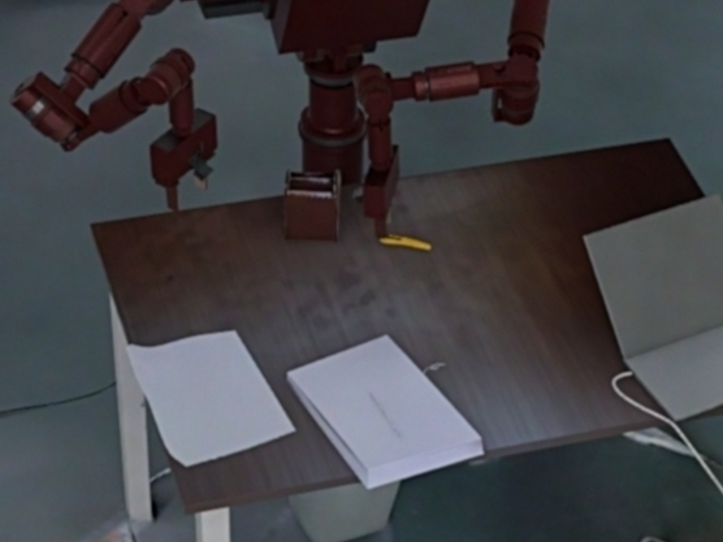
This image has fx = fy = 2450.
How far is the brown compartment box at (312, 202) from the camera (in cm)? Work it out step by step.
True span ≈ 13.4 cm
Edge pixels: (312, 172), (312, 240)
Apparent span = 240 - 172 = 68 px
Depth = focal length * true span / apparent span = 2450 * 13.4 / 68 = 482.8 cm
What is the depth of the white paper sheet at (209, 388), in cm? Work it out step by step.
True span ≈ 21.5 cm
Edge pixels: (153, 413), (257, 368)
Apparent span = sqrt((257 - 153)^2 + (413 - 368)^2) = 113 px
Depth = focal length * true span / apparent span = 2450 * 21.5 / 113 = 466.2 cm
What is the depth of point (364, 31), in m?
4.797
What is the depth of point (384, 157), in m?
4.609
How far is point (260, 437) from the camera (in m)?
4.340
